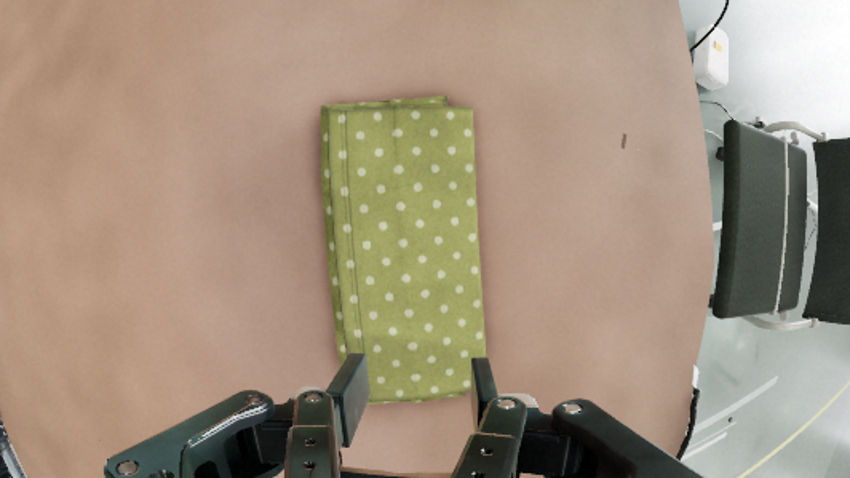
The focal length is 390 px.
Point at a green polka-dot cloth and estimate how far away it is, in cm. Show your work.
Position in the image: (390, 170)
Endpoints: (327, 254), (479, 246)
Size in the image = √((479 - 327)² + (254 - 246)²) = 152 px
Real size ≈ 15.5 cm
Distance from the camera = focal length × real size / size in the image = 390 × 15.5 / 152 = 39.8 cm
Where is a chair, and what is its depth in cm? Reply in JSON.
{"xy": [767, 171], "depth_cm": 80.9}
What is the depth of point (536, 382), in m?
0.425
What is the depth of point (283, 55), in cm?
37.2
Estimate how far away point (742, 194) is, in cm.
78.4
